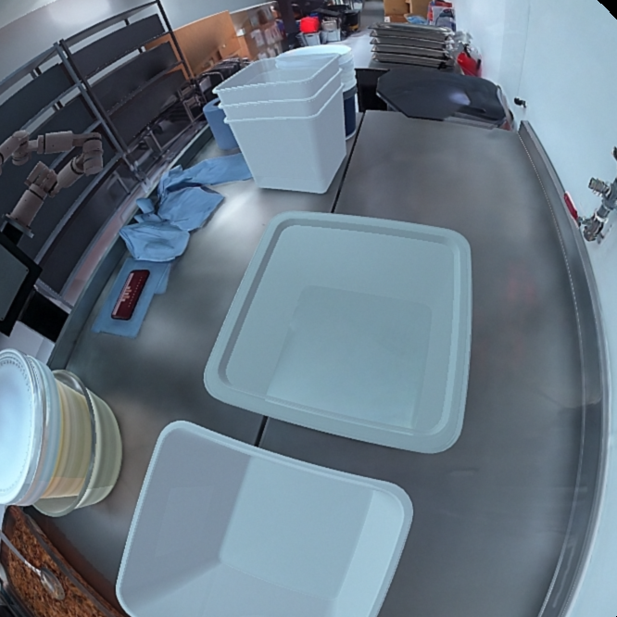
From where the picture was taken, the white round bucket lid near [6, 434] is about 28.8 centimetres away.
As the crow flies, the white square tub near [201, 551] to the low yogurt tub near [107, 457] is 25.1 centimetres.
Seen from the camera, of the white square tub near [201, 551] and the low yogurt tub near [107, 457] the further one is the low yogurt tub.
